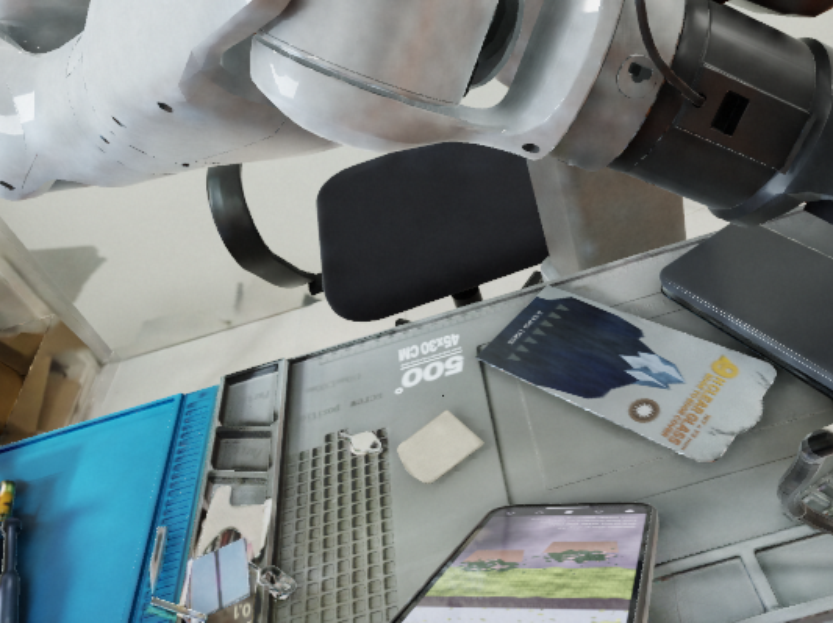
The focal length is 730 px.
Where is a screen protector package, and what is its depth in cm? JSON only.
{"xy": [675, 402], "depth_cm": 38.7}
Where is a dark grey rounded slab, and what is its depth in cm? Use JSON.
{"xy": [816, 305], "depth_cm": 39.5}
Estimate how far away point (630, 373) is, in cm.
40.9
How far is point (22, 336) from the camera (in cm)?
165.3
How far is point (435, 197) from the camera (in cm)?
116.8
